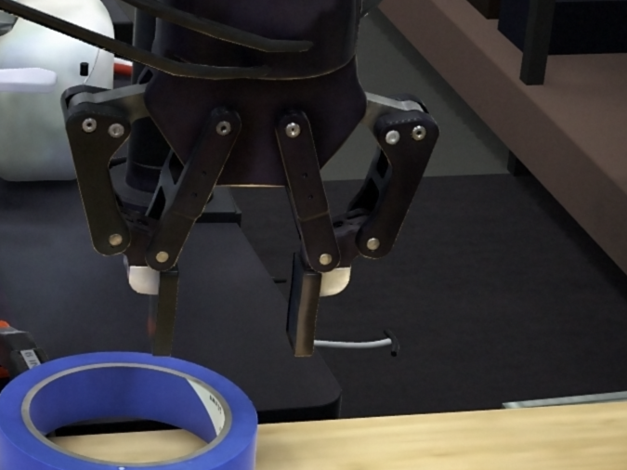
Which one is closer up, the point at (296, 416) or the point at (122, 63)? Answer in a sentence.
Weighing the point at (296, 416) against the point at (122, 63) for camera distance, the nearer is the point at (296, 416).
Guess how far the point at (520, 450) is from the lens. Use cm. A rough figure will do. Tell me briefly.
The depth of the point at (520, 450) is 83 centimetres.
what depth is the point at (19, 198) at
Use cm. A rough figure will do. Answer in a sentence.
The camera sees the point at (19, 198) at a depth of 123 centimetres.
